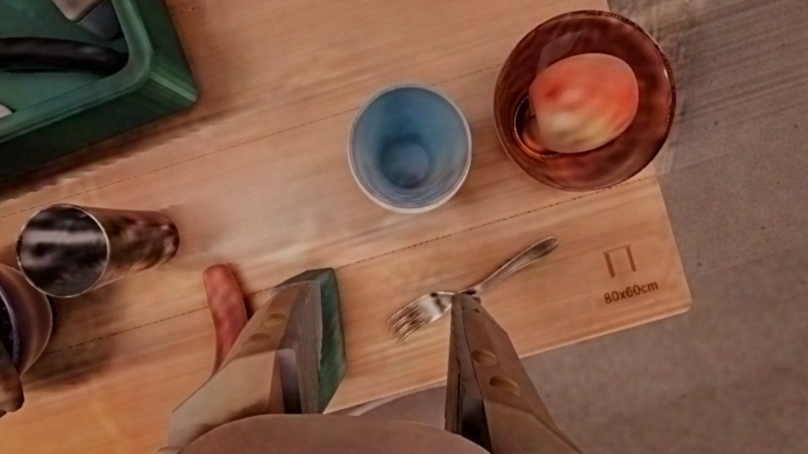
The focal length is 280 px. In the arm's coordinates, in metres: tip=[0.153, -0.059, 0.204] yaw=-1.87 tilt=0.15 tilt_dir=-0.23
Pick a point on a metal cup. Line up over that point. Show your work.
Metal cup: at (54, 254)
Where the gripper would land: (390, 261)
Gap right in the image ≈ -0.280 m
Gap up in the image ≈ 0.017 m
Image right, in the arm's axes = (cos(yaw), sin(yaw)) = (cos(-1.87), sin(-1.87)) = (-0.295, -0.956)
Image up, in the arm's axes = (-sin(yaw), cos(yaw)) = (0.956, -0.295)
Move = gap right · image right + gap up · image up = -0.280 · (-0.295, -0.956) + 0.017 · (0.956, -0.295) = (0.099, 0.263) m
New position = tip + move = (0.153, -0.059) + (0.099, 0.263) = (0.252, 0.204) m
Distance to move = √(0.099² + 0.263²) = 0.281 m
Already lined up (within 0.02 m)? 0.281 ≥ 0.02, so no
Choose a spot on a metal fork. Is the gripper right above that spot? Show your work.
Metal fork: at (439, 299)
Where the gripper would land: (390, 261)
Gap right in the image ≈ 0.051 m
Gap up in the image ≈ -0.040 m
Image right, in the arm's axes = (cos(yaw), sin(yaw)) = (cos(-1.87), sin(-1.87)) = (-0.295, -0.956)
Image up, in the arm's axes = (-sin(yaw), cos(yaw)) = (0.956, -0.295)
Move = gap right · image right + gap up · image up = 0.051 · (-0.295, -0.956) + (-0.040) · (0.956, -0.295) = (-0.053, -0.037) m
New position = tip + move = (0.153, -0.059) + (-0.053, -0.037) = (0.100, -0.096) m
Distance to move = √((-0.053)² + (-0.037)²) = 0.065 m
Lined up (within 0.02 m)? 0.065 ≥ 0.02, so no
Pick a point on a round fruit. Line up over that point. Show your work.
Round fruit: at (598, 111)
Where the gripper would land: (390, 261)
Gap right in the image ≈ 0.157 m
Gap up in the image ≈ 0.126 m
Image right, in the arm's axes = (cos(yaw), sin(yaw)) = (cos(-1.87), sin(-1.87)) = (-0.295, -0.956)
Image up, in the arm's axes = (-sin(yaw), cos(yaw)) = (0.956, -0.295)
Move = gap right · image right + gap up · image up = 0.157 · (-0.295, -0.956) + 0.126 · (0.956, -0.295) = (0.074, -0.187) m
New position = tip + move = (0.153, -0.059) + (0.074, -0.187) = (0.227, -0.246) m
Distance to move = √(0.074² + (-0.187)²) = 0.201 m
Already lined up (within 0.02 m)? 0.201 ≥ 0.02, so no
